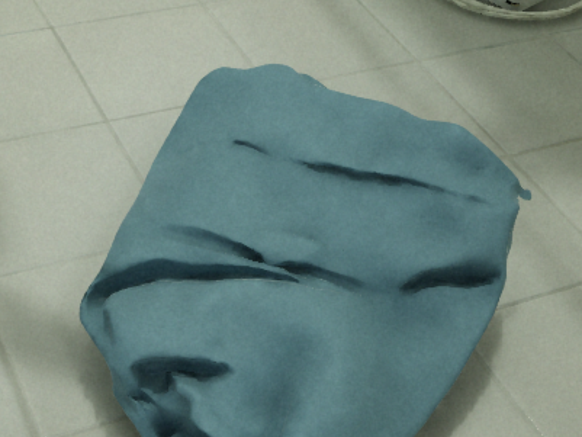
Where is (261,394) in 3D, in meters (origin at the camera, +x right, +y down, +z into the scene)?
(-0.013, 0.077, 0.534)

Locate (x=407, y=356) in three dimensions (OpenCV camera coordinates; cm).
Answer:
(5.3, 6.3, 55.6)

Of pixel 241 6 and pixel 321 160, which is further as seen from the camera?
pixel 241 6

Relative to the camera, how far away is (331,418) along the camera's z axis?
50.5cm

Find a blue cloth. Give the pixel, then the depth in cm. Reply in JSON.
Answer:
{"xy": [308, 301], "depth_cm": 54.3}

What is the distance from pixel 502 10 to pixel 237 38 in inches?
7.81

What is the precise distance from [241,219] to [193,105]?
105 millimetres

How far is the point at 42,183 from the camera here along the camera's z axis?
27.24 inches

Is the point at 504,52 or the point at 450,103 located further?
the point at 504,52

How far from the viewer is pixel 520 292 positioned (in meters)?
0.67

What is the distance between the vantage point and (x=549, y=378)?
621 mm

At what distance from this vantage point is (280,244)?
22.71 inches

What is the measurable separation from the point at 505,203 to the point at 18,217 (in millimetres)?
268

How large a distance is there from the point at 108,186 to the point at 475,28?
1.048 feet

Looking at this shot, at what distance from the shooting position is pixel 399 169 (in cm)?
58.3

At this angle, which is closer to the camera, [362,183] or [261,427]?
[261,427]

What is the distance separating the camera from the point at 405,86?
80.8 cm

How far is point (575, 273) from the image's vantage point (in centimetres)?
68.4
